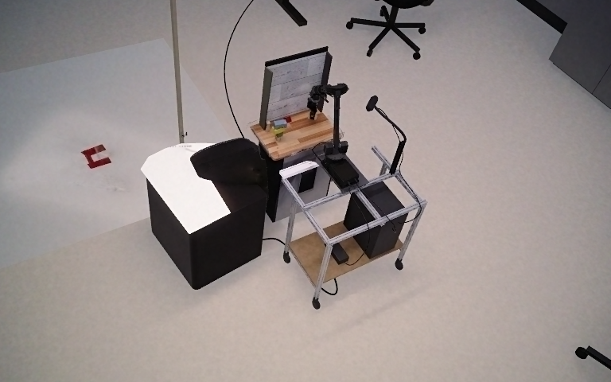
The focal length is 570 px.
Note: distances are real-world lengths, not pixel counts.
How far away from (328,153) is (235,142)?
0.430 meters

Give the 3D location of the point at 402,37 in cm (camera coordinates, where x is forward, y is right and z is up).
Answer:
(429.3, 73.8, 116.0)

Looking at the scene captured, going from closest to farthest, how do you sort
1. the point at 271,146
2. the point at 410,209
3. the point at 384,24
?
the point at 410,209 → the point at 271,146 → the point at 384,24

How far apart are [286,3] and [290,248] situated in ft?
8.088

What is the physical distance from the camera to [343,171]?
2.589m

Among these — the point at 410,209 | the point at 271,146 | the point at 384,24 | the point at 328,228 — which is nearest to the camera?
the point at 410,209

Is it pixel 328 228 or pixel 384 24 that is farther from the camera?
pixel 384 24

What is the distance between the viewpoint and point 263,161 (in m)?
2.619

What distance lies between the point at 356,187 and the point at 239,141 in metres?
0.582

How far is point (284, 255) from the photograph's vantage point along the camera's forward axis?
2944 millimetres

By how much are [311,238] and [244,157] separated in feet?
1.916

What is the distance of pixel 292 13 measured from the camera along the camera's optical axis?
444.6cm

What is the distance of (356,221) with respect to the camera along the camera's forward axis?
2.832 meters

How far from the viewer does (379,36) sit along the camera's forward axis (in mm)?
4254

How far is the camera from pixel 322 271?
2.580m

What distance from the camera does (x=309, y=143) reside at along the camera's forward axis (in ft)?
9.203

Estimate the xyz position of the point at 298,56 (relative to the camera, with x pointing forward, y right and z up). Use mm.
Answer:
(2648, -32, 630)

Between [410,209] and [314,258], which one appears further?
[314,258]

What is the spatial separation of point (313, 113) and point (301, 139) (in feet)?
0.476

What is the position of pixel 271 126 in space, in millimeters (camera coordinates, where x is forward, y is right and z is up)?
(2854, -170, 327)

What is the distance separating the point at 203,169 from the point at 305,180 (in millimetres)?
598

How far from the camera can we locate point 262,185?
2667 mm
